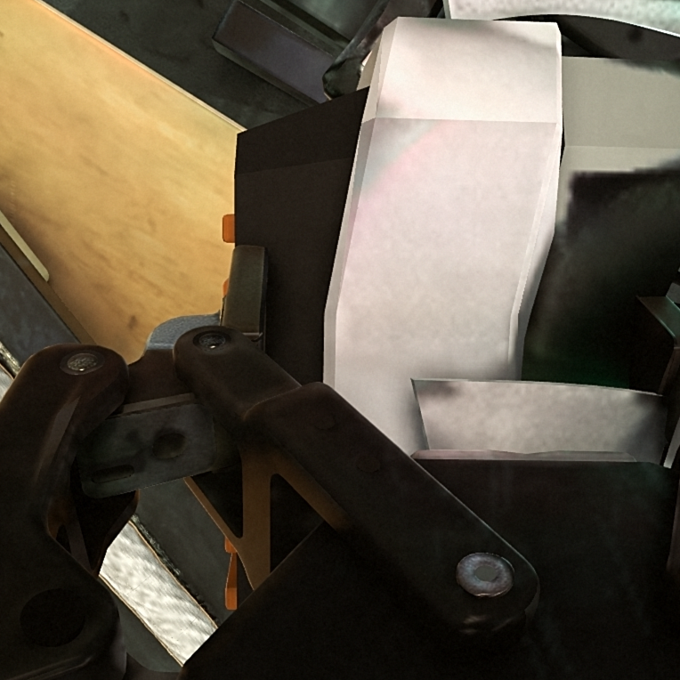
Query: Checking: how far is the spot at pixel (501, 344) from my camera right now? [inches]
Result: ~5.2 inches
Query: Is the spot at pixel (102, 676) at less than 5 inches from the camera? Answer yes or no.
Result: yes
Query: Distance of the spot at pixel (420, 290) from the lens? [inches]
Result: ~5.1 inches
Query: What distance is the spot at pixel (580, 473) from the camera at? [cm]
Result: ~9.2 centimetres
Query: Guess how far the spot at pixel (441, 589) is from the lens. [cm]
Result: ~6.7 centimetres
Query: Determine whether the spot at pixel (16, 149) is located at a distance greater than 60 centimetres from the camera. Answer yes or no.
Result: no
